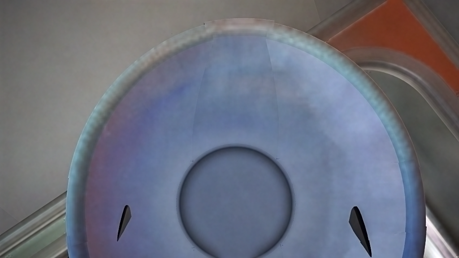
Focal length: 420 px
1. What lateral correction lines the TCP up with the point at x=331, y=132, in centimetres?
Right 2.8 centimetres.
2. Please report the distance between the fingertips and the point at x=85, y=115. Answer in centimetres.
15.8 centimetres.
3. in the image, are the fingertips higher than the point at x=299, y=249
Yes.
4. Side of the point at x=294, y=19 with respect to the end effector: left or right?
Right.
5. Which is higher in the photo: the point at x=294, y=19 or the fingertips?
The point at x=294, y=19.
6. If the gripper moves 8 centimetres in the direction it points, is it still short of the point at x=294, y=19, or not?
Yes.
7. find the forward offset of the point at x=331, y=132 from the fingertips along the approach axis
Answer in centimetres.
0.7 centimetres.
